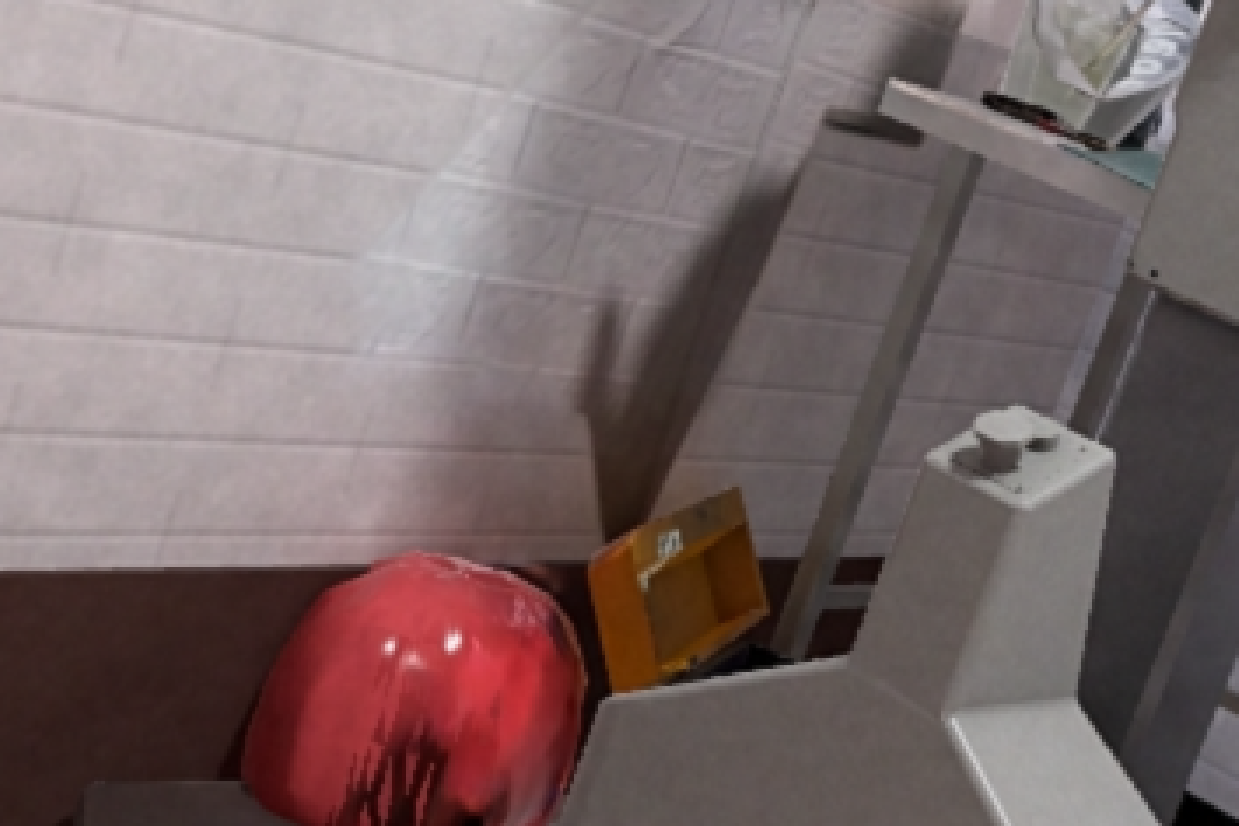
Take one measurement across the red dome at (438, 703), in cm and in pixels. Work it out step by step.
True size ≈ 27.9 cm
Opposite edges: (270, 676), (580, 727)
Apparent size = √((580 − 270)² + (727 − 676)²) = 314 px
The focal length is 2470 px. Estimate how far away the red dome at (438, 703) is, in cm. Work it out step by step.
Depth = focal length × true size ÷ apparent size = 2470 × 27.9 ÷ 314 = 219.5 cm
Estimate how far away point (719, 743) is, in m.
1.683
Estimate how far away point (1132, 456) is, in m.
1.806
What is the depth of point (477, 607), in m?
2.107
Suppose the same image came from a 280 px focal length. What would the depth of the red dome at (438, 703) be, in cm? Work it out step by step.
Depth = focal length × true size ÷ apparent size = 280 × 27.9 ÷ 314 = 24.9 cm
